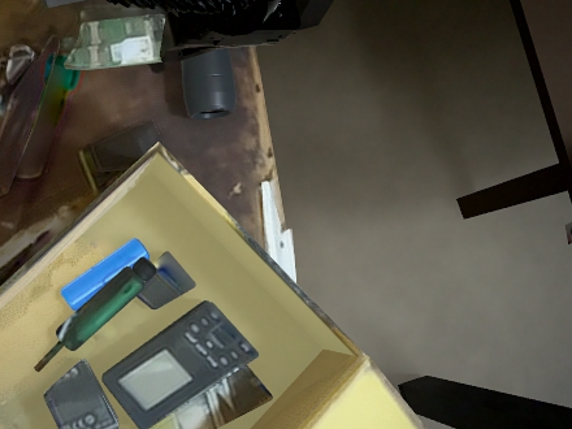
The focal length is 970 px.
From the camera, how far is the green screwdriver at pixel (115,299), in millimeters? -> 665 mm
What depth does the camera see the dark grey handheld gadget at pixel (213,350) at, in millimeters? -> 666 mm
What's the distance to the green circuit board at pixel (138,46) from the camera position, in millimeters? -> 710 mm
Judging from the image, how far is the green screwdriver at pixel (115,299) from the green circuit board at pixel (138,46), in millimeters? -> 187 mm
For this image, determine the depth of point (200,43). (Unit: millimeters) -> 542 mm
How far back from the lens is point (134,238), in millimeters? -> 695 mm
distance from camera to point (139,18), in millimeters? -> 712 mm
